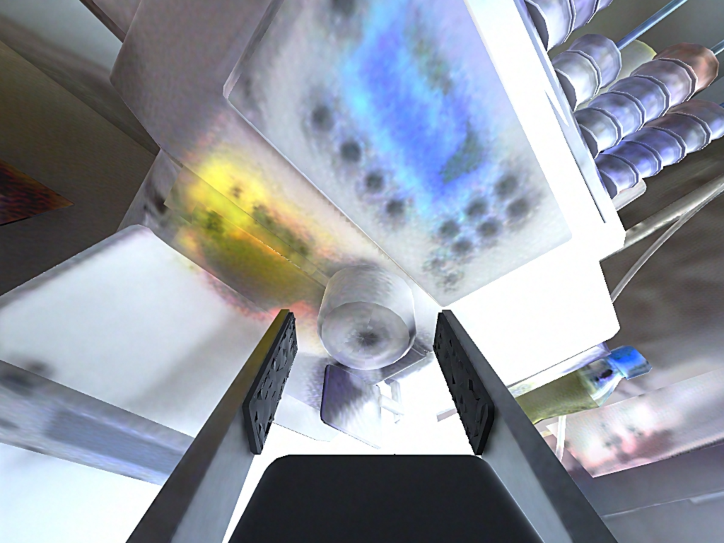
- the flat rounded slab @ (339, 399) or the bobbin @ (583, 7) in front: bobbin
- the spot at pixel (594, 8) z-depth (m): 0.086
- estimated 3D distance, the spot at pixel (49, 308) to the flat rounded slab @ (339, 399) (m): 0.130
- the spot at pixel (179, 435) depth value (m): 0.087
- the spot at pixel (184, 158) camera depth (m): 0.100
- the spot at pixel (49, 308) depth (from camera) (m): 0.079
